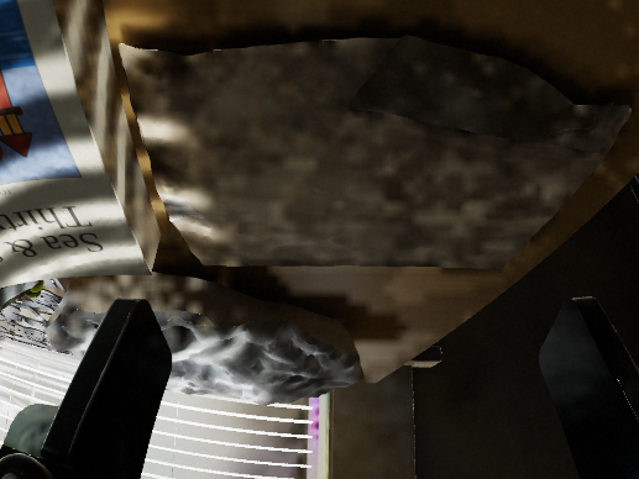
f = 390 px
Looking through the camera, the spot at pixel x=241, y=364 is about 25 cm away.
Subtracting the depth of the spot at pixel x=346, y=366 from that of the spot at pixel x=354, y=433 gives 22 cm.
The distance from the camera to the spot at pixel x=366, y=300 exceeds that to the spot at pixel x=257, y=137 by 12 cm.
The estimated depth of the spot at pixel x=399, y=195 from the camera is 14 cm.
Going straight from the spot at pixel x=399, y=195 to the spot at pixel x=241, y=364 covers 17 cm.
